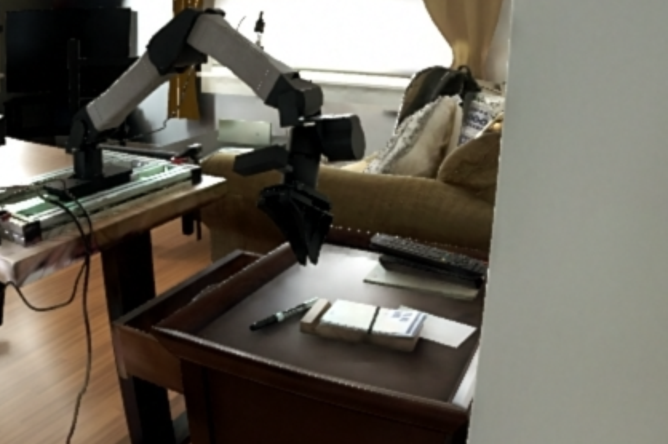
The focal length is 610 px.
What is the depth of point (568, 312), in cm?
37.1
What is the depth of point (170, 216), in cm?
119.0
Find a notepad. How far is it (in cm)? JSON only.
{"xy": [341, 315], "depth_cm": 83.4}
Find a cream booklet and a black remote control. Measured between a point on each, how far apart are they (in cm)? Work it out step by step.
Cream booklet: at (385, 278), depth ≈ 101.2 cm
Black remote control: at (385, 248), depth ≈ 102.0 cm
Gap in the image plane ≈ 5.1 cm
Depth gap = 102.0 - 101.2 = 0.8 cm
Distance = √(gap in the image plane² + depth gap²) = √(5.1² + 0.8²) = 5.2 cm
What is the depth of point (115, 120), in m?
1.04
